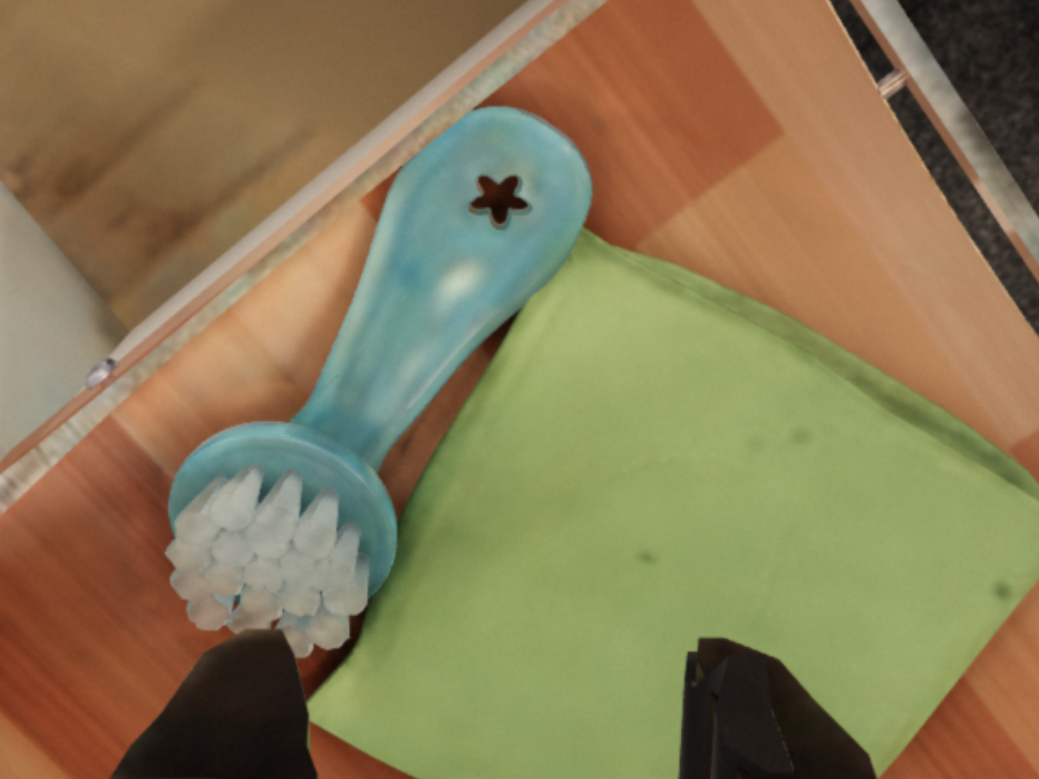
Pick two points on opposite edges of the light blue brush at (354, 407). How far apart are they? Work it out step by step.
Real size ≈ 9.9 cm
Endpoints: (216, 630), (536, 116)
Apparent size = √((536 − 216)² + (630 − 116)²) = 605 px
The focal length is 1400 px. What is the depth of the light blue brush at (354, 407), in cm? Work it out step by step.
Depth = focal length × real size ÷ apparent size = 1400 × 9.9 ÷ 605 = 22.9 cm
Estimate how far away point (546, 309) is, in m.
0.229
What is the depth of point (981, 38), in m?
0.709
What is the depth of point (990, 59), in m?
0.712
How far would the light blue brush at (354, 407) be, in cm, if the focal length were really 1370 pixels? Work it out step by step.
Depth = focal length × real size ÷ apparent size = 1370 × 9.9 ÷ 605 = 22.4 cm
